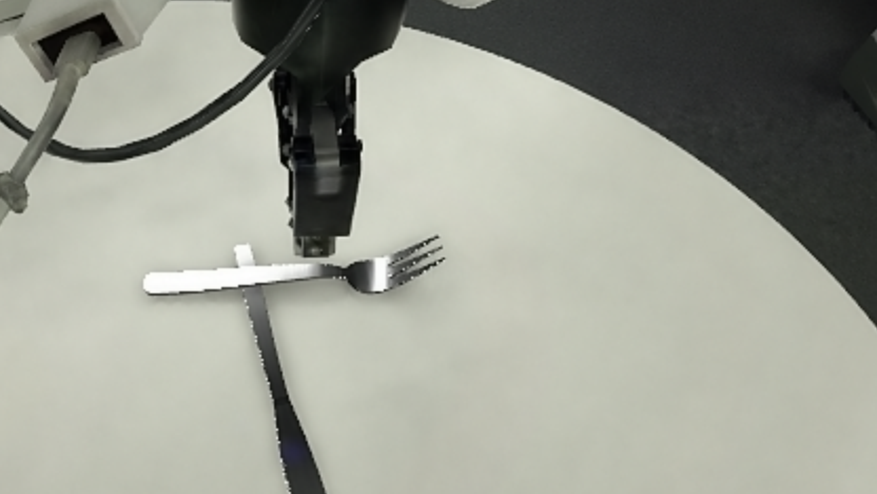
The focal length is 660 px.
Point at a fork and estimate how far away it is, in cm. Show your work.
Pixel: (376, 283)
Opposite edges: (170, 295), (446, 258)
Size in the image = sqrt((446 - 170)^2 + (295 - 258)^2) = 278 px
Physical size ≈ 17.1 cm
Distance = focal length * physical size / size in the image = 660 * 17.1 / 278 = 40.6 cm
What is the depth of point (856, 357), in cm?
37.8
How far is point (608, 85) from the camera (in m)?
1.849
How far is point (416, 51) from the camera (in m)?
0.593
